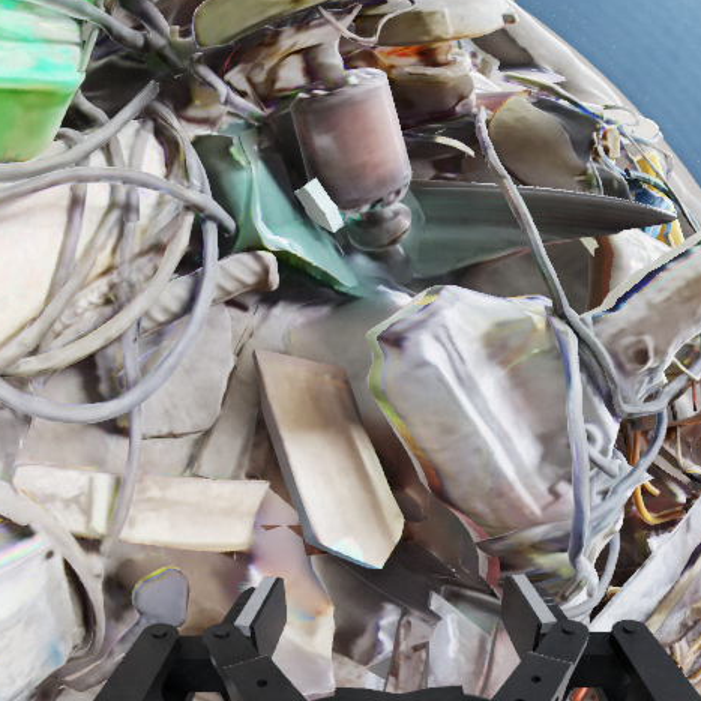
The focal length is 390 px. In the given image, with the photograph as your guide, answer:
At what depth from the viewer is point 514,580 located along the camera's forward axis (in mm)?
115

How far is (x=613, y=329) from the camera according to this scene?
16.6 cm

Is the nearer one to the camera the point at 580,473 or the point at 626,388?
the point at 580,473

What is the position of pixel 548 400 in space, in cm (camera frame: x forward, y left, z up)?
(17.7, -9.9, -2.4)

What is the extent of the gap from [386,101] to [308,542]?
0.970 ft

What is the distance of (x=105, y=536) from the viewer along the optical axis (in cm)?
18.3

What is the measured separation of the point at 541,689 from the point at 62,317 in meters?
0.27

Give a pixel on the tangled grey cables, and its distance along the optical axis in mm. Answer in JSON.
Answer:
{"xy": [126, 188], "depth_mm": 190}

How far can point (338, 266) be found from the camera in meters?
0.29

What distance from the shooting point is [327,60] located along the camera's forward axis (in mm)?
210

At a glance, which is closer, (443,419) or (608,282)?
(443,419)

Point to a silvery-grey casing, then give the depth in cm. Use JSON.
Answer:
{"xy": [524, 440], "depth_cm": 18.4}

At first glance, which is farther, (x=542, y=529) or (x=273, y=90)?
(x=273, y=90)

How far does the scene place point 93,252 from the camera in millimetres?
184

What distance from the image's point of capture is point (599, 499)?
0.656 feet

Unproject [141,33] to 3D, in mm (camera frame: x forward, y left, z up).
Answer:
(168, 136, 202)

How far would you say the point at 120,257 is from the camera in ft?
0.70

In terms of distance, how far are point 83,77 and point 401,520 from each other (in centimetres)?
31.7

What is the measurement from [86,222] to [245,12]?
5.64 inches
